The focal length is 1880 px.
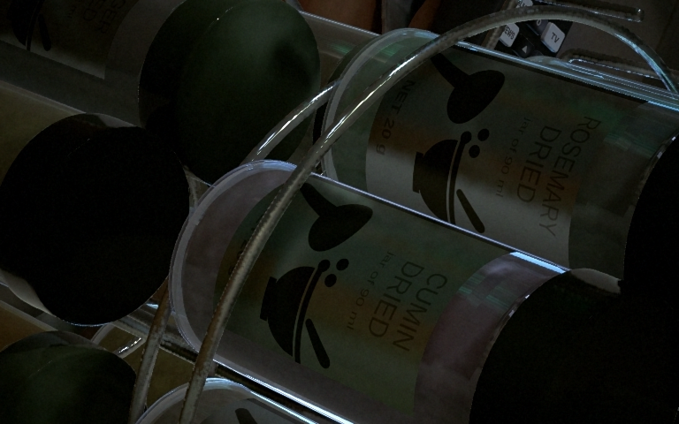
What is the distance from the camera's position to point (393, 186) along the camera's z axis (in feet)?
1.210

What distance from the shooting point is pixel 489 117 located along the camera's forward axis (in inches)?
13.96

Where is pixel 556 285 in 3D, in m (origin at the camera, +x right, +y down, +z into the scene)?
(0.036, 0.012, 0.314)

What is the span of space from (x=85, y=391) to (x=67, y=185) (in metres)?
0.049

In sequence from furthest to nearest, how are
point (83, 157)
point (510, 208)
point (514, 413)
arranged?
point (83, 157), point (510, 208), point (514, 413)

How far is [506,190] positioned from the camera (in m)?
0.348

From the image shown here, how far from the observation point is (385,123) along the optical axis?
369 millimetres

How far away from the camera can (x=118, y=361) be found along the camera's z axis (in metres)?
0.412

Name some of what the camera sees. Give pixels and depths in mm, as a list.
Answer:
- wire rack (141, 321): 512 mm

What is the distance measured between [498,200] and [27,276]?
0.338 ft

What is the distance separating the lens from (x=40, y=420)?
40.1 cm

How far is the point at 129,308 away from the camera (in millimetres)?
410

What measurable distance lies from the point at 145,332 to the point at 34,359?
0.033m

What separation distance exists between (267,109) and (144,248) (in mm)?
44

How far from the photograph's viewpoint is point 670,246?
32.3 cm

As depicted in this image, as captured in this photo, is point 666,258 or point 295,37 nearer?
point 666,258

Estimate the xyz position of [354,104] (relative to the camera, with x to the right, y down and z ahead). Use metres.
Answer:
(0.003, -0.020, 0.349)
